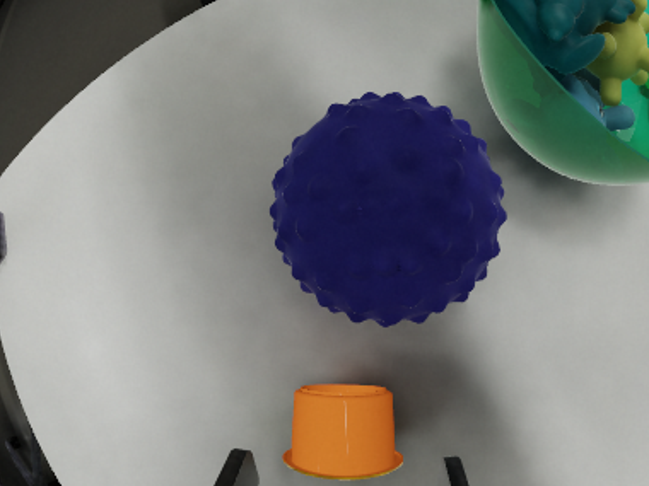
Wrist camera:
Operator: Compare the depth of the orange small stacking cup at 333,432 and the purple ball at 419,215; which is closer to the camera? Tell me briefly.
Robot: The purple ball, I think.
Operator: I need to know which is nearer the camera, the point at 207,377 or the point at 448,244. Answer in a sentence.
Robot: The point at 448,244 is nearer.
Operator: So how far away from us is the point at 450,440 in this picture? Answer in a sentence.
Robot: I'd estimate 14.0 centimetres.
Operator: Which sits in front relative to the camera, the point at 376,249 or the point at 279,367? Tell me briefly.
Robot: Closer: the point at 376,249
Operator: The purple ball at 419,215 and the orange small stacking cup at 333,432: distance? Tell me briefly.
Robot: Straight line: 8.5 centimetres.
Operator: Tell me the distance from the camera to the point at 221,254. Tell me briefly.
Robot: Estimated at 17.0 centimetres.
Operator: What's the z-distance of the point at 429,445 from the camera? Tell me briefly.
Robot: 14.1 centimetres or so.
